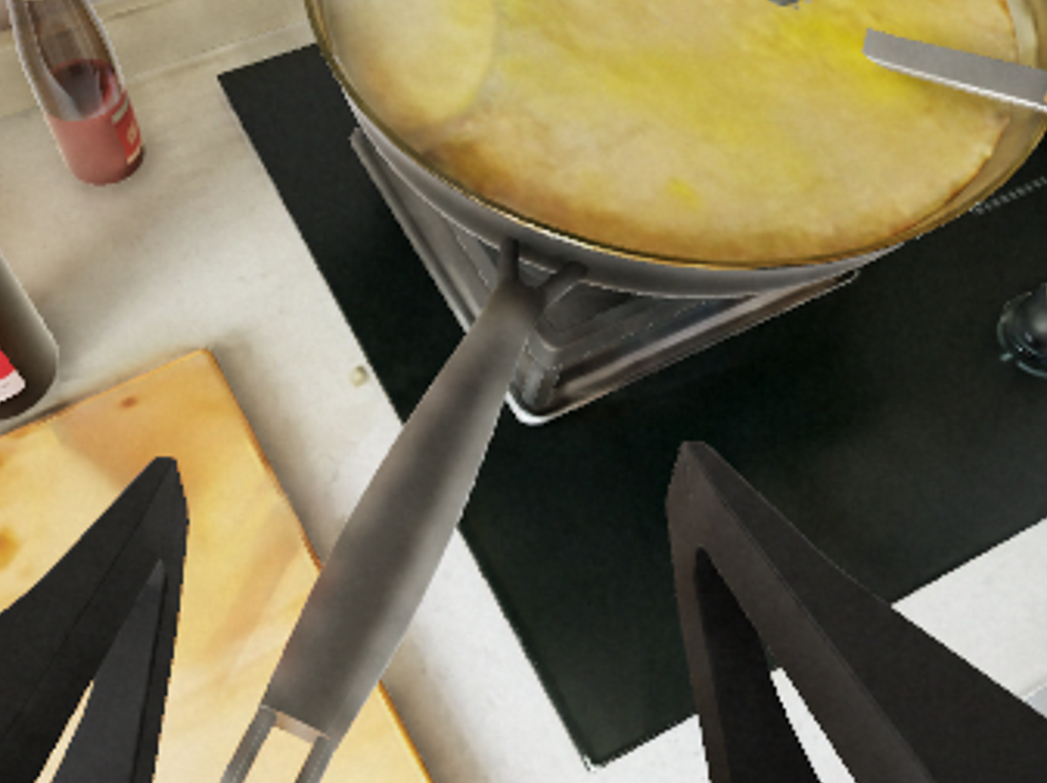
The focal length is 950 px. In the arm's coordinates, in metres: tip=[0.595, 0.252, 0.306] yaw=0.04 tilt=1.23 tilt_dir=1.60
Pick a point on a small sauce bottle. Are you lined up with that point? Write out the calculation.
Small sauce bottle: at (88, 128)
Where the gripper would land if it went straight down: (397, 737)
Gap right in the picture ≈ -0.170 m
Gap up in the picture ≈ 0.307 m
Picture right, in the arm's axes = (cos(yaw), sin(yaw)) = (cos(0.04), sin(0.04)) = (0.999, 0.040)
Picture up, in the arm's axes = (-sin(yaw), cos(yaw)) = (-0.040, 0.999)
Move = gap right × picture right + gap up × picture up = -0.170 × (0.999, 0.040) + 0.307 × (-0.040, 0.999) = (-0.182, 0.300) m
New position = tip + move = (0.595, 0.252) + (-0.182, 0.300) = (0.413, 0.552) m
Distance to move = √((-0.182)² + 0.300²) = 0.351 m
Lined up (within 0.02 m)? 0.351 ≥ 0.02, so no
